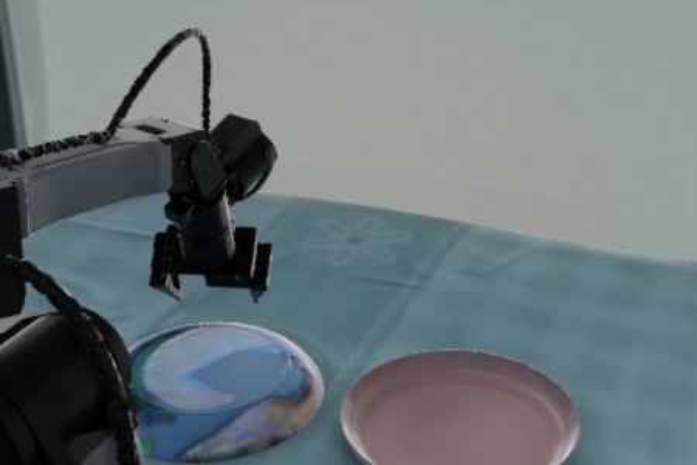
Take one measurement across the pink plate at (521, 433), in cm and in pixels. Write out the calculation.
Real span: about 25.0 cm
Opposite edges: (340, 424), (580, 424)
Span in pixels = 580 - 340 = 240 px
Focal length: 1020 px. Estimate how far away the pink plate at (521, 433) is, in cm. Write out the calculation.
Distance = focal length * real span / span in pixels = 1020 * 25.0 / 240 = 106.2 cm
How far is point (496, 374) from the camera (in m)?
1.160
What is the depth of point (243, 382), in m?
1.104
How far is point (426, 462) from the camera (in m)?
1.032
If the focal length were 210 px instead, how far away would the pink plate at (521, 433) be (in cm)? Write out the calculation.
Distance = focal length * real span / span in pixels = 210 * 25.0 / 240 = 21.9 cm
